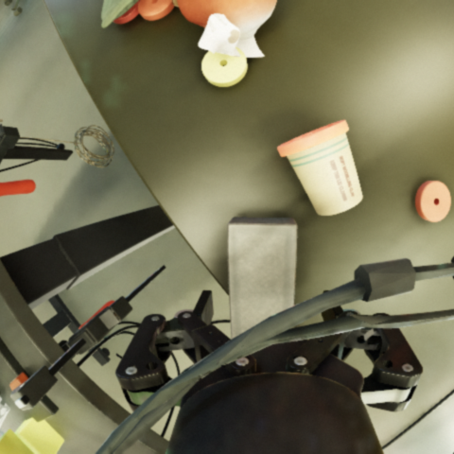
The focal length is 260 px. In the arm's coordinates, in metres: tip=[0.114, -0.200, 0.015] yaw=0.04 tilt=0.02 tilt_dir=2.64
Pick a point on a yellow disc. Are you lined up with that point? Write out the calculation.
Yellow disc: pixel (218, 60)
Spot straight below the gripper: (267, 287)
Error right in the picture ≈ -0.038 m
Error up in the picture ≈ 0.192 m
Picture right, in the arm's axes = (cos(yaw), sin(yaw)) = (cos(0.04), sin(0.04)) = (0.999, 0.040)
Picture up, in the arm's axes = (-sin(yaw), cos(yaw)) = (-0.040, 0.999)
Move = error right × picture right + error up × picture up = -0.038 × (0.999, 0.040) + 0.192 × (-0.040, 0.999) = (-0.046, 0.190) m
Target = tip + move = (0.114, -0.200) + (-0.046, 0.190) = (0.068, -0.010) m
Length of the move = √((-0.046)² + 0.190²) = 0.195 m
Lined up (within 0.02 m)? 0.195 ≥ 0.02, so no
